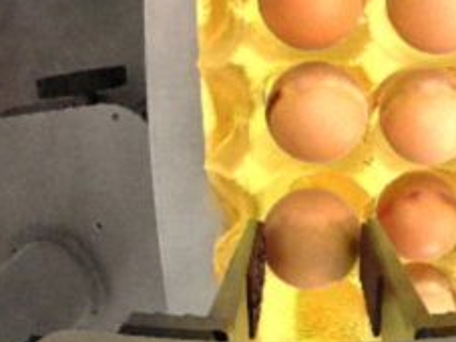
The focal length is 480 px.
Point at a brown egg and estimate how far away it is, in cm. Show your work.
Location: (310, 230)
Edges: (312, 187), (312, 289)
Size in pixels = 289 - 187 = 102 px
Actual size ≈ 4.2 cm
Distance = focal length * actual size / size in pixels = 480 * 4.2 / 102 = 19.8 cm
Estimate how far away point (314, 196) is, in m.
0.195
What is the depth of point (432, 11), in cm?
17.6
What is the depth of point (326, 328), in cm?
24.2
